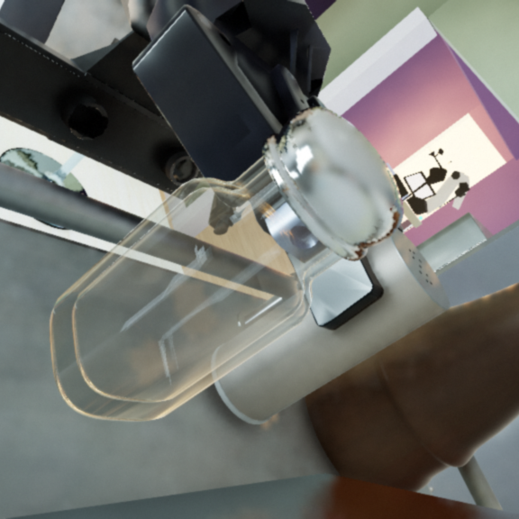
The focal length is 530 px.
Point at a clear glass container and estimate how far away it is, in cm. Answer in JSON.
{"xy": [158, 337], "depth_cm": 12.3}
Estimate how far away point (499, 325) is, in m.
0.208
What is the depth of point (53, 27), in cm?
29.7
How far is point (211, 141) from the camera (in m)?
0.161
